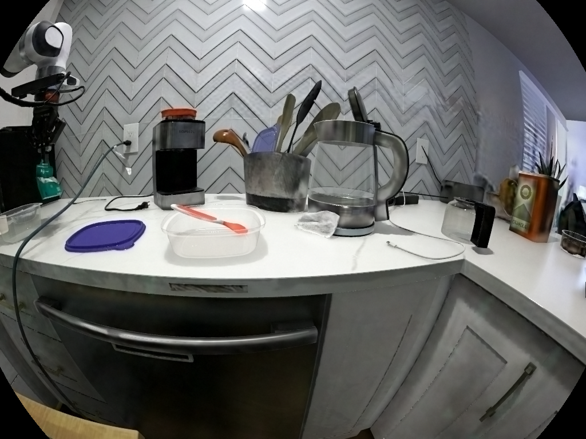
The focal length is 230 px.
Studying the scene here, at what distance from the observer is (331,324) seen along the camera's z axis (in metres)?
0.34

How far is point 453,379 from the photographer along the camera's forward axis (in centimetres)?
32.0

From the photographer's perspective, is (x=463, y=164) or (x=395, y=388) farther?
(x=463, y=164)

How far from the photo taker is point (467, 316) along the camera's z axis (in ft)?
1.08

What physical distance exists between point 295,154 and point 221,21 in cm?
72.4

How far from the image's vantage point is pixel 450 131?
0.94 metres

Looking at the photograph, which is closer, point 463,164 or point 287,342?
point 287,342

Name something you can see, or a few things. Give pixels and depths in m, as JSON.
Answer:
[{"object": "orange canister", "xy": [534, 208], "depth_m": 0.424}, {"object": "black coffee maker", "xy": [175, 165], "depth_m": 0.653}, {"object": "gray utensil container", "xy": [289, 186], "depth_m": 0.571}, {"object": "glass pitcher", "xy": [337, 152], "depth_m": 0.413}, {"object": "purple lid", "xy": [111, 237], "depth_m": 0.340}, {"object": "black utensil", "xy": [313, 96], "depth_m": 0.542}]

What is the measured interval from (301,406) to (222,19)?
133.7cm

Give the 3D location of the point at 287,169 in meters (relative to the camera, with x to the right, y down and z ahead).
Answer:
(-0.014, -0.125, 0.557)

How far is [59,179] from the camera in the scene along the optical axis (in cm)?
67.7

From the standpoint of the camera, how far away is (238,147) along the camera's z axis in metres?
0.65

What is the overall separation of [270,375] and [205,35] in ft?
3.72

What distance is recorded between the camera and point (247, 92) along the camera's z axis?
0.76 m

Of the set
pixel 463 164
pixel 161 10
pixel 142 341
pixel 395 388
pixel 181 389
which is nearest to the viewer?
pixel 142 341

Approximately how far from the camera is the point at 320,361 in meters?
0.36

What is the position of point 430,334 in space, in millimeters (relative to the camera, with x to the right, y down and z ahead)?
(336, 281, 430)

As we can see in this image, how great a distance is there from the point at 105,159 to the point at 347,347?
1098mm
